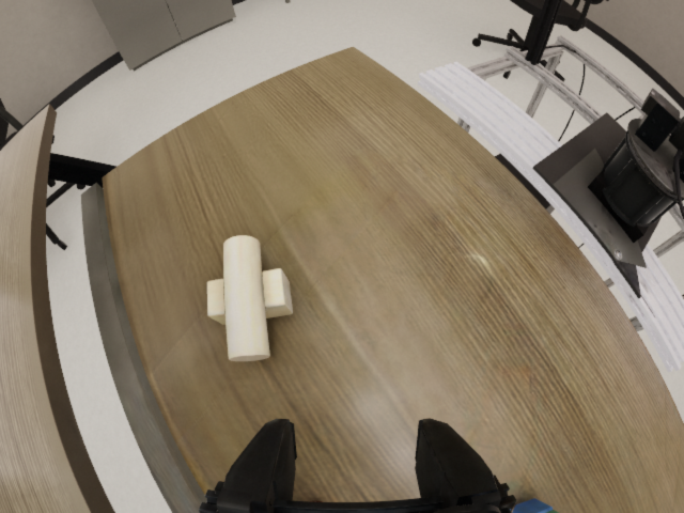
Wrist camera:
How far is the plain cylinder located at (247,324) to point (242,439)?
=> 96 millimetres
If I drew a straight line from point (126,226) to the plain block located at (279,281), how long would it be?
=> 210 millimetres
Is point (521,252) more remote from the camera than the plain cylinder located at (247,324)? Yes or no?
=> yes
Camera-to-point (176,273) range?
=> 269 millimetres
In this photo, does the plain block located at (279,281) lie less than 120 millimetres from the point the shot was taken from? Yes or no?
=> no
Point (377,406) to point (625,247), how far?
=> 312 millimetres
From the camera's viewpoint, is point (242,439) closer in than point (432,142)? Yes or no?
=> yes
